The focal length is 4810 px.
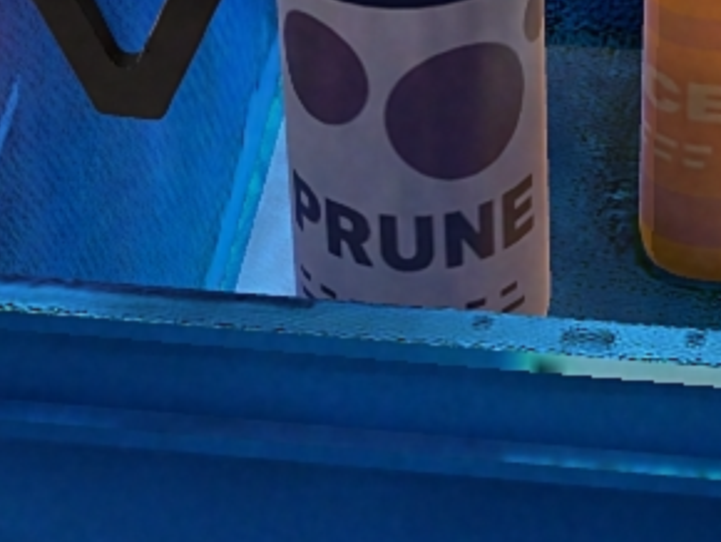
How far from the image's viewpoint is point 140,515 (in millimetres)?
1112

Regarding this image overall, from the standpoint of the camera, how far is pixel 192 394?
1.07 m

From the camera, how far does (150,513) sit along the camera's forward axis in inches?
43.74

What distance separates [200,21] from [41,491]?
17.9 centimetres

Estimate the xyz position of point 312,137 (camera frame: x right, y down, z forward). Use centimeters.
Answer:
(-1.2, -3.2, 117.5)

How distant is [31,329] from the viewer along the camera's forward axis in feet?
3.50

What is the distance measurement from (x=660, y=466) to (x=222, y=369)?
9.9 centimetres

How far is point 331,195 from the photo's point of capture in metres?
1.18

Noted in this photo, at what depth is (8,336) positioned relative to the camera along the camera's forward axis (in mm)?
1072

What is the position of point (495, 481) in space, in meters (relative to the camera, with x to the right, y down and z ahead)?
(0.031, 0.047, 1.087)

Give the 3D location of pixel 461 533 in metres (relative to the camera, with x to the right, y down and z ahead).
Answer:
(0.023, 0.060, 1.100)

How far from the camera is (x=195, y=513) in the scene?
1109mm

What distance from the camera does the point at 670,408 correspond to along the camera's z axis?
105.7 cm

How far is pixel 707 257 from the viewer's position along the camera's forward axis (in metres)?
1.56
